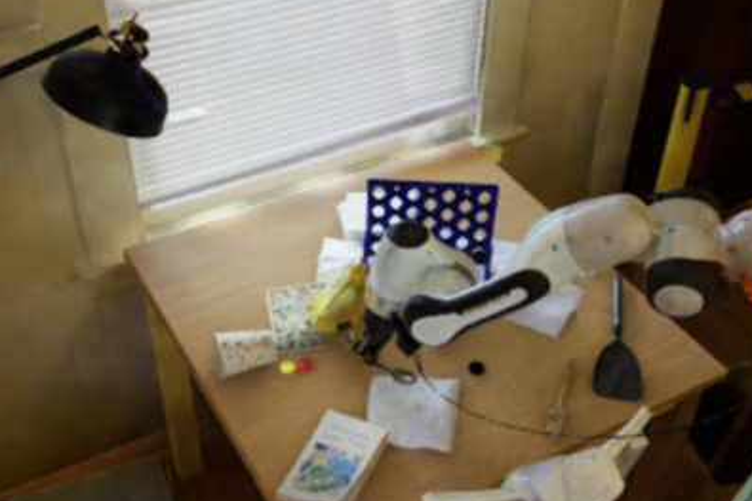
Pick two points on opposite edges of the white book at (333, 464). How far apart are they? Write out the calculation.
Actual size ≈ 12.2 cm
Opposite edges: (304, 449), (365, 481)
Size in the image = √((365 - 304)² + (481 - 449)²) = 69 px
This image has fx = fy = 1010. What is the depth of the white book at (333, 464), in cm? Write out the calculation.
Distance = focal length × actual size / size in the image = 1010 × 12.2 / 69 = 178.6 cm
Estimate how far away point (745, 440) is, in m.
2.755
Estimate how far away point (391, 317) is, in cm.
175.8
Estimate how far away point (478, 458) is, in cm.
179.5
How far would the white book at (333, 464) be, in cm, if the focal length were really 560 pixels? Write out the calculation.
Distance = focal length × actual size / size in the image = 560 × 12.2 / 69 = 99.0 cm
